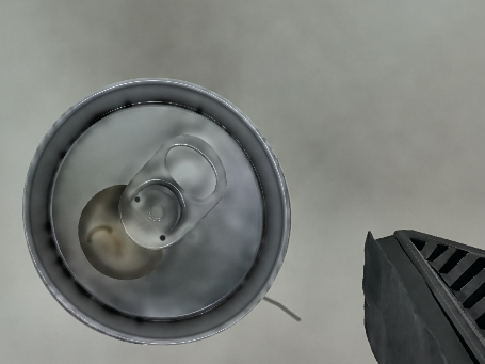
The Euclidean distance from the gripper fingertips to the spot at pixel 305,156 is 18 cm.
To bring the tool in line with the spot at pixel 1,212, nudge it left.
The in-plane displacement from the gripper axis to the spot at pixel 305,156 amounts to 6 cm to the right and 3 cm down.
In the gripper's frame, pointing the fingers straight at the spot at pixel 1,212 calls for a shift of 7 cm to the left and 5 cm down.
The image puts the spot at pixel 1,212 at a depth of 29 cm.
